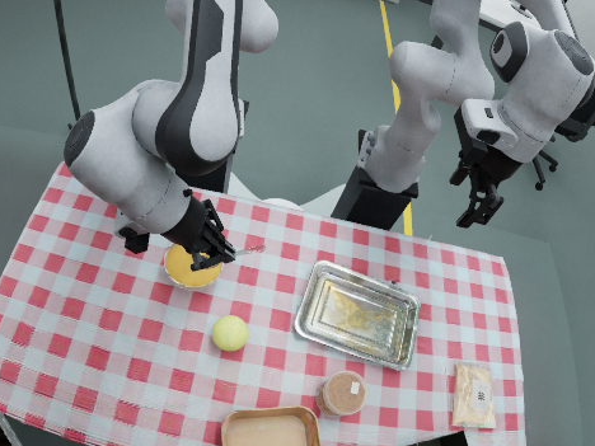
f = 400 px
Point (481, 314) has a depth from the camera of 35.3 inches.
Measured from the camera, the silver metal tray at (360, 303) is 33.0 inches away.
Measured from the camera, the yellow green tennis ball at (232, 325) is 26.6 inches away.
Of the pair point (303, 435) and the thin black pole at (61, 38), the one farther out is the thin black pole at (61, 38).
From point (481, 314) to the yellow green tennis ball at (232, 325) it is 24.0 inches.
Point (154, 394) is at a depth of 24.9 inches.
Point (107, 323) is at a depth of 26.8 inches.
